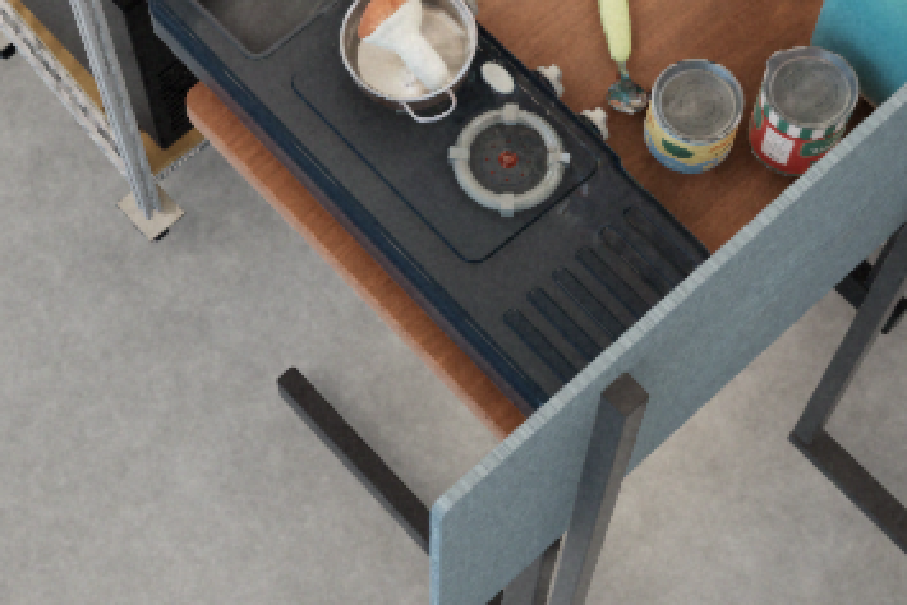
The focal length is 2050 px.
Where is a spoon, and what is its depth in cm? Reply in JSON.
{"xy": [619, 42], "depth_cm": 153.7}
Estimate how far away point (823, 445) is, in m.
2.108
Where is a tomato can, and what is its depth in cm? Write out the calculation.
Pixel: (780, 134)
Edge pixels: (784, 173), (822, 48)
Size in pixels = √((822 - 784)² + (173 - 48)²) = 131 px
Actual size ≈ 9.9 cm
Depth = focal length × actual size / size in pixels = 2050 × 9.9 / 131 = 154.9 cm
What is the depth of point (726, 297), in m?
1.294
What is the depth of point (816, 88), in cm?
144.4
